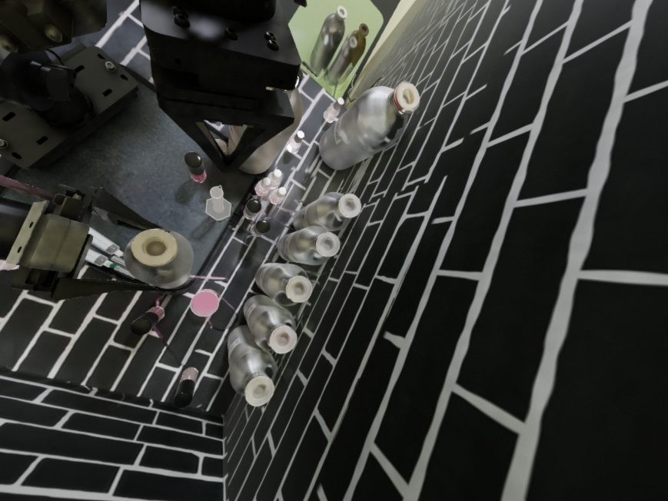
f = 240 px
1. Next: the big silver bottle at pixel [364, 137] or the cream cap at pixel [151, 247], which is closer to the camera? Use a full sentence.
Depth-wise, of the big silver bottle at pixel [364, 137] and the cream cap at pixel [151, 247], the nearer is the cream cap.
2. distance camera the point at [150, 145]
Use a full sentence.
The estimated depth of the point at [150, 145] from the camera is 0.414 metres.
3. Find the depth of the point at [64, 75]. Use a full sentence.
From the viewpoint of this photo, the point at [64, 75] is 0.268 metres away.
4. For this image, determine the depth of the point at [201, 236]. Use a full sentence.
The picture puts the point at [201, 236] at a depth of 0.445 metres.
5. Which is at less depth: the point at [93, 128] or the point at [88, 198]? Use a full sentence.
Of the two, the point at [93, 128] and the point at [88, 198], the one nearest the camera is the point at [88, 198].
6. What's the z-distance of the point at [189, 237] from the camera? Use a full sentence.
In this image, the depth of the point at [189, 237] is roughly 0.437 metres.
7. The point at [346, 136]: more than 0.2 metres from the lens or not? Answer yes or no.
Yes.
